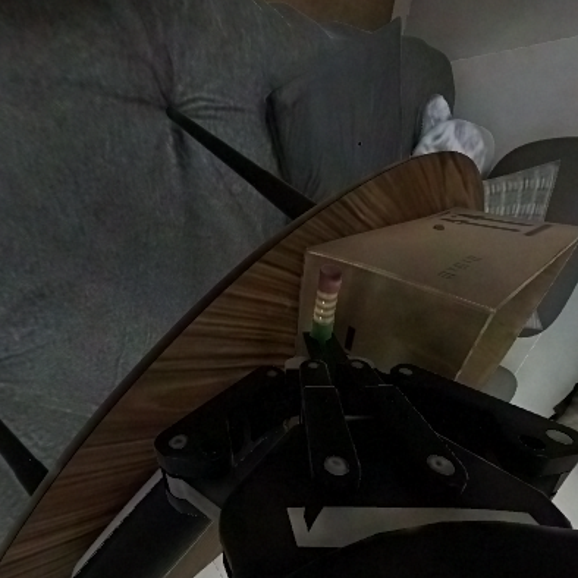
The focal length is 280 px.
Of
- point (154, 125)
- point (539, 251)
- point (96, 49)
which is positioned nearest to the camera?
point (539, 251)

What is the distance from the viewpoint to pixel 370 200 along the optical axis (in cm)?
22.9

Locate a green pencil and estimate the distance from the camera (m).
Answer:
[320, 322], 0.146 m

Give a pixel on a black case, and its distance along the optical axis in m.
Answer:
(126, 565), 0.119 m

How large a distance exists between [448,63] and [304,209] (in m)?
1.191

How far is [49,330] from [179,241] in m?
0.302

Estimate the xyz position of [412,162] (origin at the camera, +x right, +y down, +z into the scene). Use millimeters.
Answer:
(89, -83, 253)

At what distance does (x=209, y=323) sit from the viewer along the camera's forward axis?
0.155 meters

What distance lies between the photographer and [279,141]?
0.711 m

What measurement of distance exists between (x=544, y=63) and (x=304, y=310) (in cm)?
144.0

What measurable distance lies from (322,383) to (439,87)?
1363 mm

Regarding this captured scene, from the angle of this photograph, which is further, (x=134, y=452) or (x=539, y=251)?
(x=539, y=251)

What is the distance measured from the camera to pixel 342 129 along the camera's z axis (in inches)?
32.50

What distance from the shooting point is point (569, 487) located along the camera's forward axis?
48.10 inches

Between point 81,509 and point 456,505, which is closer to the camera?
point 456,505

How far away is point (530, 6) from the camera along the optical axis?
129.5 cm

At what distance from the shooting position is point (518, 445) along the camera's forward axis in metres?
0.078

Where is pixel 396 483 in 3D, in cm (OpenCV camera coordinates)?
(2.7, 5.0, 6.3)

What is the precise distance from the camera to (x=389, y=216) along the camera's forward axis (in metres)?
0.257
